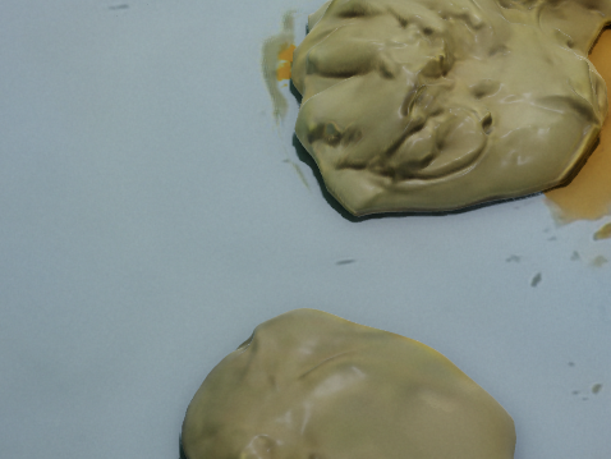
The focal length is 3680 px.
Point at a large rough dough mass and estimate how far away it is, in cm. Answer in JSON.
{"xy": [479, 90], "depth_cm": 274.2}
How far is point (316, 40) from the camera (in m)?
2.809
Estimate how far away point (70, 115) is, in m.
2.810
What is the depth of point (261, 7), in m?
2.901
